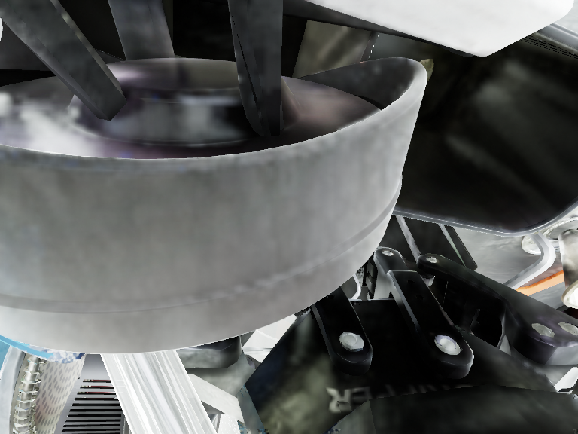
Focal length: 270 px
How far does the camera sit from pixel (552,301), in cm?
50.7 centimetres
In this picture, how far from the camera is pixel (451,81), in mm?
165 millimetres
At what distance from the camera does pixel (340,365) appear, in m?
0.069 metres
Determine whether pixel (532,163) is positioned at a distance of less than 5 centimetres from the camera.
Nope
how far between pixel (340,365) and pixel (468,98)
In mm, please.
162 millimetres
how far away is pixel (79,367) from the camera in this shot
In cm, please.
15.3 centimetres
